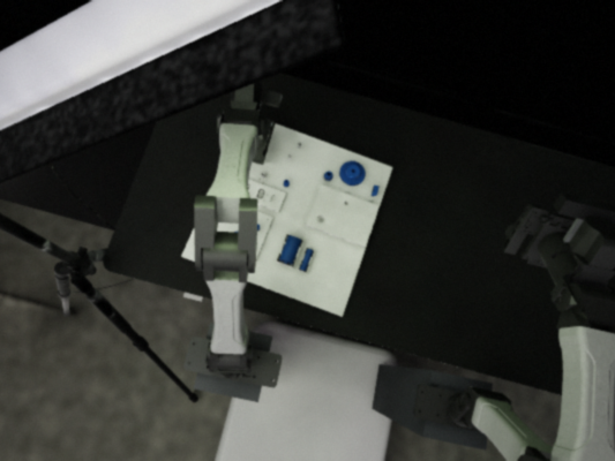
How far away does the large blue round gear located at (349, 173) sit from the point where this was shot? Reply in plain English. From the viewpoint of this photo, the large blue round gear located at (349, 173) is 111.9 centimetres away.
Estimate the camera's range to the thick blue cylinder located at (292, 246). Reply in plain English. Looking through the camera, the thick blue cylinder located at (292, 246) is about 105.3 centimetres away.
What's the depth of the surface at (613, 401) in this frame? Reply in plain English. The distance between the lens and the surface at (613, 401) is 61.2 centimetres.
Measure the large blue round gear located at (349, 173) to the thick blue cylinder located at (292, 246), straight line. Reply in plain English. The estimated distance from the thick blue cylinder located at (292, 246) to the large blue round gear located at (349, 173) is 22.4 centimetres.
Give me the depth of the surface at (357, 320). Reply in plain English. The z-distance from the camera to the surface at (357, 320) is 106.3 centimetres.
